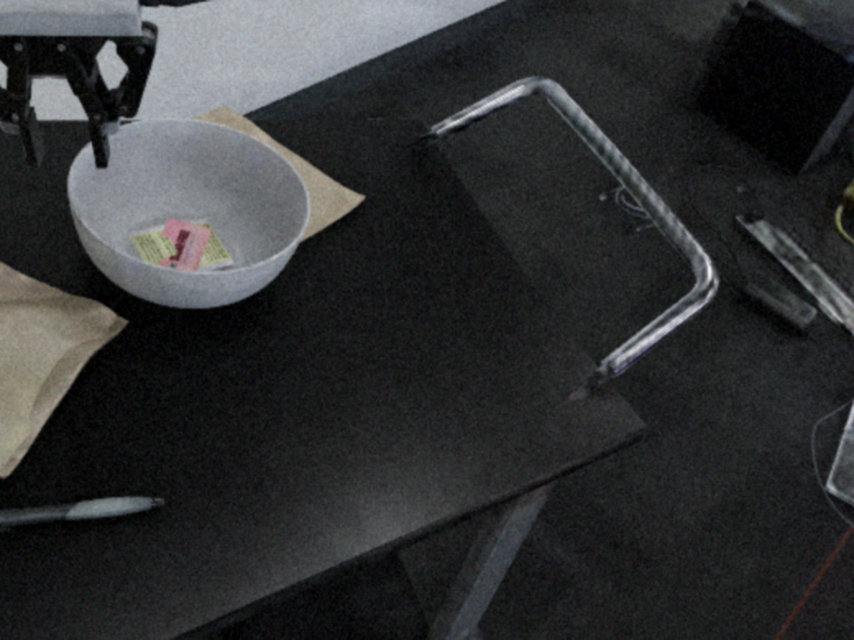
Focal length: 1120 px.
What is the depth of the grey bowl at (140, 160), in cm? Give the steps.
True span: about 16.9 cm
Opposite edges: (72, 213), (310, 213)
Span in the image = 310 - 72 = 238 px
Distance from the camera = focal length * true span / span in the image = 1120 * 16.9 / 238 = 79.5 cm
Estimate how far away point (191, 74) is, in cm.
224.0
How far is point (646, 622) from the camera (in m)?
1.893
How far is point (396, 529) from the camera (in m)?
0.711
